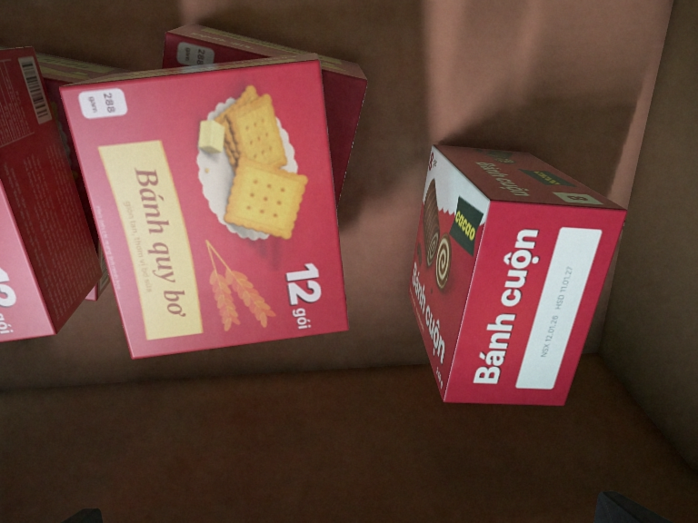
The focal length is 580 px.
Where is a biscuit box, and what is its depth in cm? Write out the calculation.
Position in the image: (254, 173)
Endpoints: (188, 66), (226, 346)
Size in pixels = √((226 - 188)² + (346 - 66)²) = 283 px
Real size ≈ 11.1 cm
Depth = focal length · real size / size in pixels = 580 · 11.1 / 283 = 22.7 cm
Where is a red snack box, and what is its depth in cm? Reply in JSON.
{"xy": [530, 274], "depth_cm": 24.4}
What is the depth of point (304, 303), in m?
0.238
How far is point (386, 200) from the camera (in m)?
0.352
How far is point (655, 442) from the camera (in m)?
0.322
